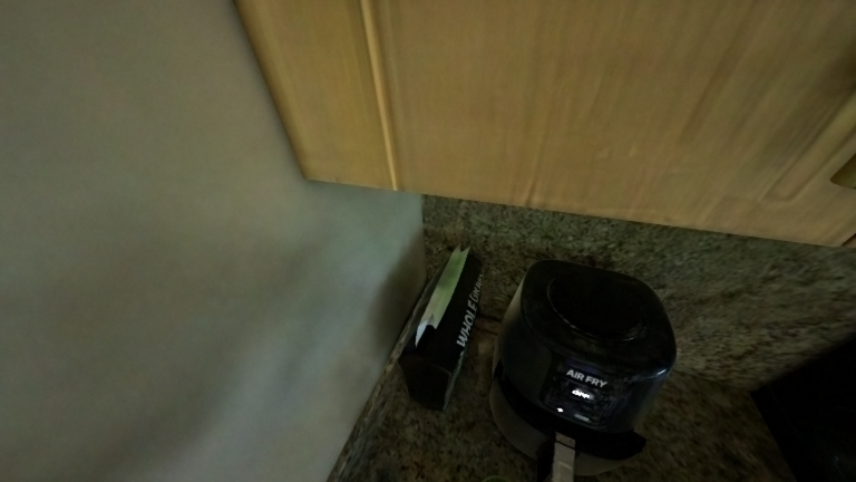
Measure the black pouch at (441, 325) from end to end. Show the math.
Actual span ~ 38.8 cm
Endpoints: (416, 401), (467, 247)
Apparent span = sqrt((467 - 416)**2 + (401 - 247)**2) = 162 px
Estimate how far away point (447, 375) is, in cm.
53.6
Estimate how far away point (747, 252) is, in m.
0.420
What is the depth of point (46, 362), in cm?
13.9
